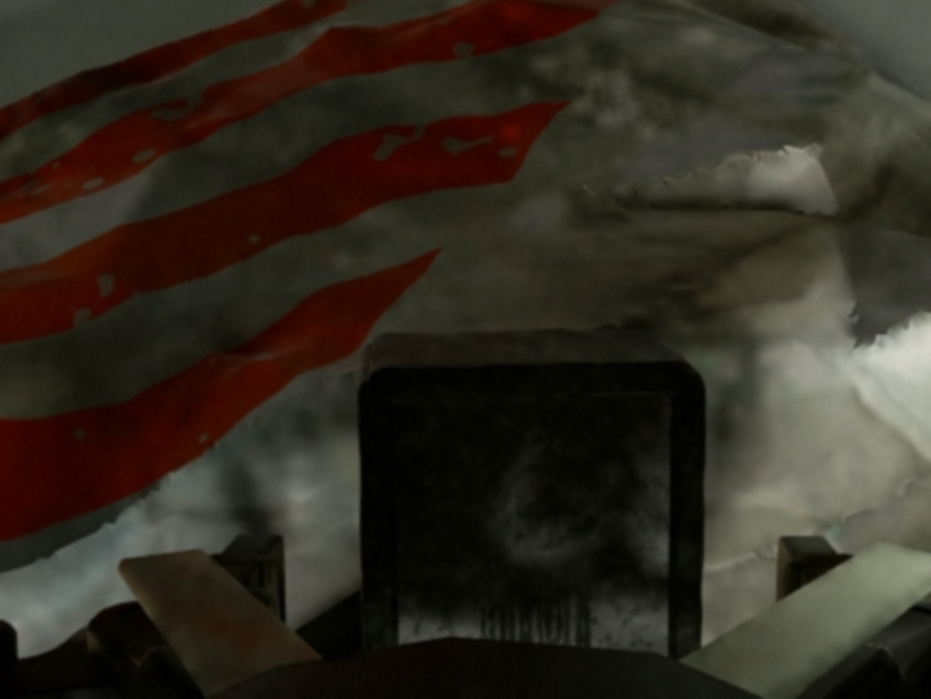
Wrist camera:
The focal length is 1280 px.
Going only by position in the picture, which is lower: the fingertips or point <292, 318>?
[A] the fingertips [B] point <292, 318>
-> A
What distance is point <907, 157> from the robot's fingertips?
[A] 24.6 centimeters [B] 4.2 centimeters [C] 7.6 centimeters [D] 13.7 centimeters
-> D
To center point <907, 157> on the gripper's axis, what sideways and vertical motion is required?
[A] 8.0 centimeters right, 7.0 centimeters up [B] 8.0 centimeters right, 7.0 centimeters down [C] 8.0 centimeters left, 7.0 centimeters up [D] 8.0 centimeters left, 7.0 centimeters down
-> A
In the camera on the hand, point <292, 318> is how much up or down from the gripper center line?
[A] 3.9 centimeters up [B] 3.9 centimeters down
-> A
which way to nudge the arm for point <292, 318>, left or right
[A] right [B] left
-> B
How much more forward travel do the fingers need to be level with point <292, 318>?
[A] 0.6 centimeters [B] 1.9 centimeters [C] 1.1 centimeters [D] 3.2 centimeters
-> D
